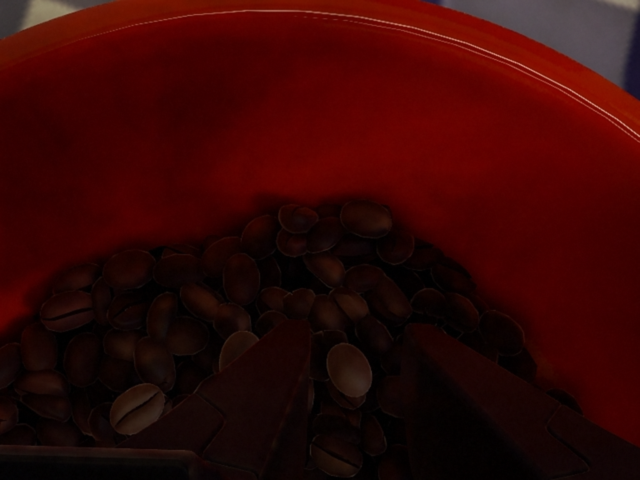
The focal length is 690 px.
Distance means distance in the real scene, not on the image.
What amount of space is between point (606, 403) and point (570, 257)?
2.9cm

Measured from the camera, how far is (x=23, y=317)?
0.127 m

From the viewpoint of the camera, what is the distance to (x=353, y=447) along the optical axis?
122 millimetres

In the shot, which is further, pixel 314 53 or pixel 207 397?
pixel 314 53

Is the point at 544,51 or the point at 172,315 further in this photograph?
the point at 172,315

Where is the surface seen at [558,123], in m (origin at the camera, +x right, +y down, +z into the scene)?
(0.033, -0.016, 0.097)

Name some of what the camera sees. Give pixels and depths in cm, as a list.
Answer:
- coffee bean (340, 367): 11.8 cm

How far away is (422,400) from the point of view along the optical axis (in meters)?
0.094

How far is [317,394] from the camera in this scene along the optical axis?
0.423ft

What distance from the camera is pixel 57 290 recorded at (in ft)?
0.408

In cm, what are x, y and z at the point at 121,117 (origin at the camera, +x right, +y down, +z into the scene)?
(-3.0, -1.9, 10.6)

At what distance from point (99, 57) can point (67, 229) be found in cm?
3.9

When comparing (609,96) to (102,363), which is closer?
(609,96)

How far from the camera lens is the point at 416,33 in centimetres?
9.3

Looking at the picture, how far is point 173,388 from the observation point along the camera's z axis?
0.414 feet

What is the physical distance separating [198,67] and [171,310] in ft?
0.151

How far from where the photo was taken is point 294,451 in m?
0.086

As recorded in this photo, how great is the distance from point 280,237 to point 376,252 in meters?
0.018
